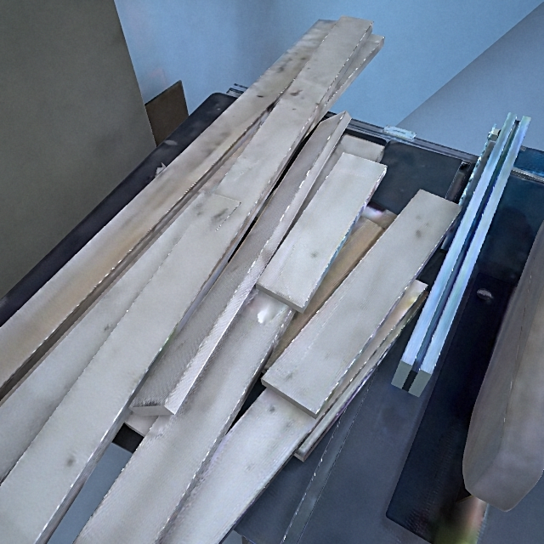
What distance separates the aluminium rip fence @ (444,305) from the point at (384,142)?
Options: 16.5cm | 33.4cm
33.4cm
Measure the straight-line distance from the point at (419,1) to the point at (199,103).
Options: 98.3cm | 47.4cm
98.3cm
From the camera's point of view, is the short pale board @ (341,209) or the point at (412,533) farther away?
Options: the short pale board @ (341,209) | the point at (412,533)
the short pale board @ (341,209)
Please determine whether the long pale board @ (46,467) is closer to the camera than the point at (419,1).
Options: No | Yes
Yes
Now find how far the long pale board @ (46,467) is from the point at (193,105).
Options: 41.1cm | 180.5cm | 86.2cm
86.2cm
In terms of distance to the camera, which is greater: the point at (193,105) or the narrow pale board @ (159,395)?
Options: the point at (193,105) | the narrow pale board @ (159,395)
the point at (193,105)
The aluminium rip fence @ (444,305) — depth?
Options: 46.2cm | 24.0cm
46.2cm
